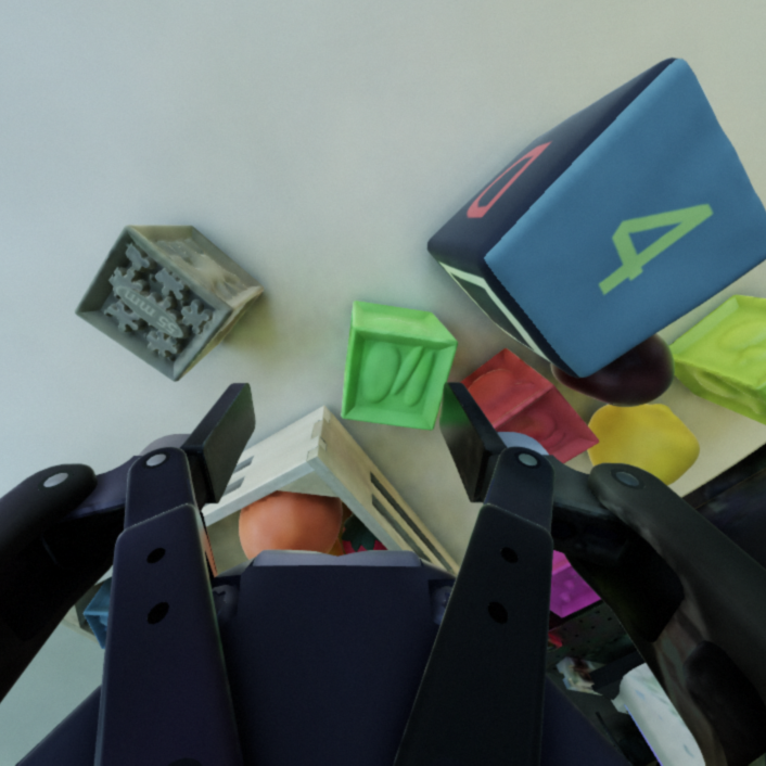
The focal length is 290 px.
the hollow block located at x=173, y=270 offset from fingertips - left by 0.079 metres, up by 0.047 metres, forward by 0.027 metres
the green block located at x=392, y=374 forward separation from fingertips along the gripper's axis - 0.028 metres
point x=418, y=21 alignment move from the tool axis - right by 0.034 metres, up by 0.157 metres
Image up/down needed from the tool axis for point x=742, y=432 - down
the green block located at x=392, y=374 left or right of hand - right
point x=742, y=432 ahead of fingertips along the gripper's pointing direction - 0.082 metres
point x=742, y=432 horizontal offset from tool tip - right by 0.316 metres
point x=418, y=21 offset from the fingertips along pointing direction - 0.081 metres
